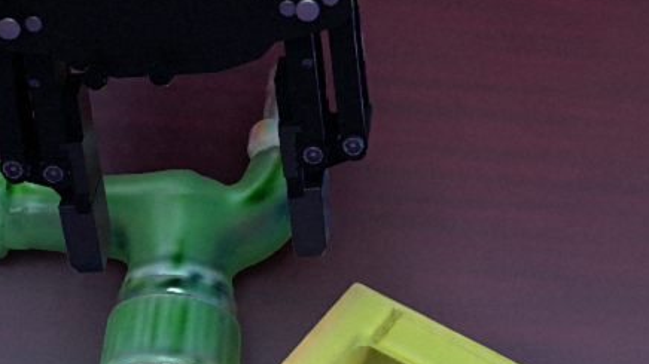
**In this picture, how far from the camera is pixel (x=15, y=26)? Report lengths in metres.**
roughly 0.648 m

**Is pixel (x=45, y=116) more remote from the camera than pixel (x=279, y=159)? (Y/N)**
N

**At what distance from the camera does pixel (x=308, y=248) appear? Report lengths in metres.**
roughly 0.680 m

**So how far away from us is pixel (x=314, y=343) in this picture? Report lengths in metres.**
roughly 0.727 m

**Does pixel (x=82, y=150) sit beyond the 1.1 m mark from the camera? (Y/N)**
N

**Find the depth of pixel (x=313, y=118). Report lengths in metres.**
roughly 0.663 m

